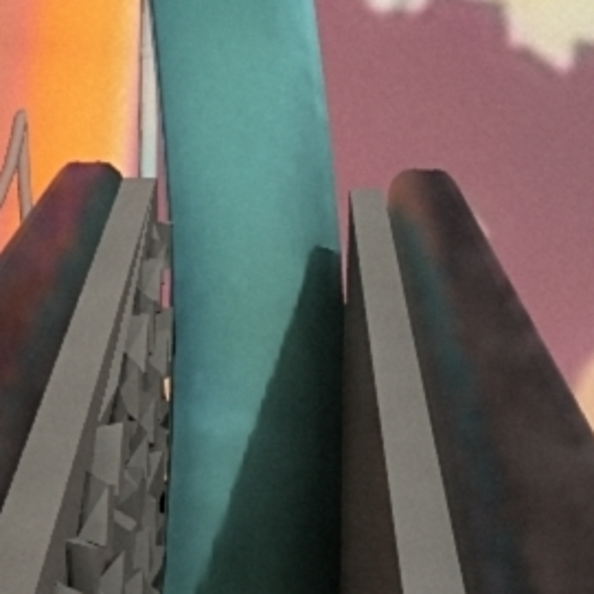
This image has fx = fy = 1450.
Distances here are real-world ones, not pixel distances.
Query: distance the point at (99, 189) and the point at (207, 226)
Round it.
Result: Approximately 0.01 m.
Query: distance the point at (426, 316) and the point at (193, 579)
Round it.
Result: Approximately 0.03 m.
Query: distance the point at (150, 500) and the point at (279, 200)
Round it.
Result: Approximately 0.02 m.
Query: What's the distance to the point at (134, 345) from the camera position? Round it.
Result: Approximately 0.07 m.
Query: What's the distance from my viewpoint to the point at (207, 226)? Round it.
Result: Approximately 0.09 m.
Query: What is the distance between the camera and the point at (99, 189)? Round it.
Result: Approximately 0.08 m.
Query: Estimate how far from the lens the point at (279, 200) is. Round it.
Result: Approximately 0.09 m.
Query: Is the point at (426, 316) less than 0.15 m out from the lens?
Result: Yes.
